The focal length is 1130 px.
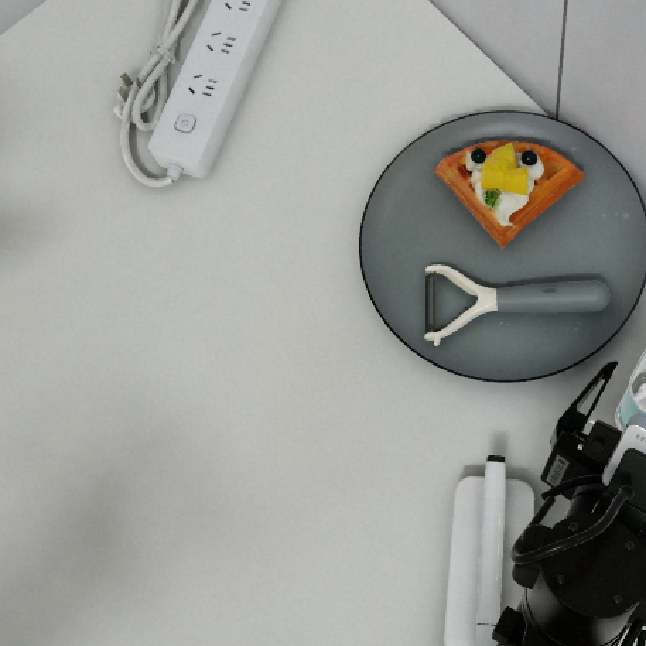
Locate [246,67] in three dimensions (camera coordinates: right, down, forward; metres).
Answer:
(-0.065, -0.219, 0.960)

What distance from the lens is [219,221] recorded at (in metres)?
0.943

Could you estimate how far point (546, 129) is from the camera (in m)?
0.900

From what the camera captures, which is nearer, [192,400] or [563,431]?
[563,431]

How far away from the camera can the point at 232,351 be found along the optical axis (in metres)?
0.910

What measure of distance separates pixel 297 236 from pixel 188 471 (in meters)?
0.206

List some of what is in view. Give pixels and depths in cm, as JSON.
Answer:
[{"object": "waffle", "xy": [523, 178], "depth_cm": 84.4}, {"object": "white power strip", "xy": [178, 150], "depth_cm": 93.0}, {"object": "white marker pen", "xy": [486, 607], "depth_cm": 78.2}, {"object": "white electrical accessory", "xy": [137, 86], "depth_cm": 96.2}]

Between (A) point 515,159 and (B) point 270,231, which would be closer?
(A) point 515,159

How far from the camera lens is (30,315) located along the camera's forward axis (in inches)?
37.22

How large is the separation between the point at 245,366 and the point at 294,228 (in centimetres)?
12.1

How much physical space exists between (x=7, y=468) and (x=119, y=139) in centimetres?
29.0

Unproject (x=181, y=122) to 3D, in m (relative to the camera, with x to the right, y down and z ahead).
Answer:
(-0.117, -0.166, 0.936)

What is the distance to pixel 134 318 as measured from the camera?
93.0 cm

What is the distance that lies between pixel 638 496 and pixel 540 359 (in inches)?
9.44

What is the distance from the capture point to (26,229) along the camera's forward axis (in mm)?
968

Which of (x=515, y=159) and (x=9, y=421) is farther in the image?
(x=9, y=421)

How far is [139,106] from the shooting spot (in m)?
0.955

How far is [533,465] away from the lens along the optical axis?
0.848 m
